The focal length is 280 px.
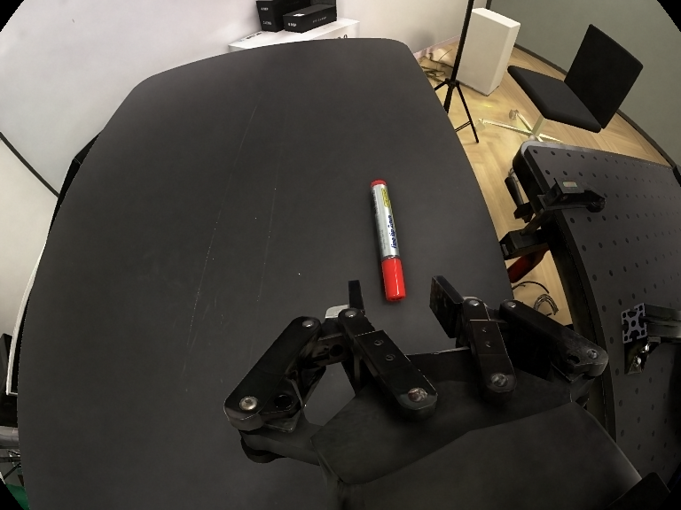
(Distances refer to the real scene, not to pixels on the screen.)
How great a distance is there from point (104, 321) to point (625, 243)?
23.60 inches

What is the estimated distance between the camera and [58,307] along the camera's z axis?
0.248 meters

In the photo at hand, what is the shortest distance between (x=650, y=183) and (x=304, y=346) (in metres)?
0.533

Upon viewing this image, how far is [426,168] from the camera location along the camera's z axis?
31.9 cm

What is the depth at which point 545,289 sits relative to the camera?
100.6 cm

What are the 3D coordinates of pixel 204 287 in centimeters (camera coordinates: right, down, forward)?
(-13.8, 3.3, 26.0)

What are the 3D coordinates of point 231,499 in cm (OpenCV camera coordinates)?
(-9.7, 21.9, 16.9)

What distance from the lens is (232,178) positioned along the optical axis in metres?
0.321

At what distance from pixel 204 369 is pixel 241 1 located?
3.959 ft

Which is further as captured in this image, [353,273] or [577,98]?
[577,98]

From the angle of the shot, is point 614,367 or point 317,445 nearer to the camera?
point 317,445

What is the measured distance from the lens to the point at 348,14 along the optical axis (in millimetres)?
1118

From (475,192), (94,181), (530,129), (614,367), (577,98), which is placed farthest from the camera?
(530,129)

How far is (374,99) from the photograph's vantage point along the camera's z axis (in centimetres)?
38.6

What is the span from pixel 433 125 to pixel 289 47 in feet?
1.303

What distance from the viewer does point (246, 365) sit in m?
0.227

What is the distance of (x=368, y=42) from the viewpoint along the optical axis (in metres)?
0.501

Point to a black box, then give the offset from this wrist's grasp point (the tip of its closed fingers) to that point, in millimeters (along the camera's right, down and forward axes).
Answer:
[304,22], offset (-166, -879, 609)
